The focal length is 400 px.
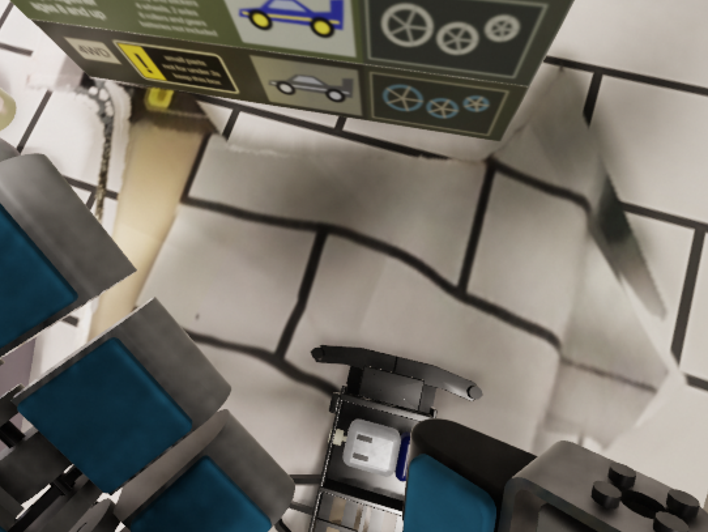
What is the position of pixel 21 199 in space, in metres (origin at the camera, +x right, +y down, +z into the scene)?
(-0.052, -0.010, 0.061)

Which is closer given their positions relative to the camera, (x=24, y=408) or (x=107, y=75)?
(x=24, y=408)

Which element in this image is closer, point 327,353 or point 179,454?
point 179,454

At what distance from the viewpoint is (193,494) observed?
77 mm

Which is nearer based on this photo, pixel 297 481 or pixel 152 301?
pixel 152 301

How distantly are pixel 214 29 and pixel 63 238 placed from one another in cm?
14.1

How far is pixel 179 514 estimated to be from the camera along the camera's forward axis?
0.251ft

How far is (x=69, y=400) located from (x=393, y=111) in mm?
174

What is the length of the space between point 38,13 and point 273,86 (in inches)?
4.38

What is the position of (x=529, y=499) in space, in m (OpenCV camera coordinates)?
(0.032, 0.043, 0.075)

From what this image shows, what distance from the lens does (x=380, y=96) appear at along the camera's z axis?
18.5 centimetres

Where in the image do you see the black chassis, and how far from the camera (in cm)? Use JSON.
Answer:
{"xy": [402, 392], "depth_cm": 16.7}

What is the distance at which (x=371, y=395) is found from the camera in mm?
167

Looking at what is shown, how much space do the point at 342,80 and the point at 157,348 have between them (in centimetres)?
14.9

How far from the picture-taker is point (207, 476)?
0.078 metres

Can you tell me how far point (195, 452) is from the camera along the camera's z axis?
8.1cm

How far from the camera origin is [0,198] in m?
0.060

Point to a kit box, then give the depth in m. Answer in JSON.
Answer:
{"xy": [514, 41], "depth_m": 0.141}

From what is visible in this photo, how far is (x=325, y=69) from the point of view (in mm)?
177
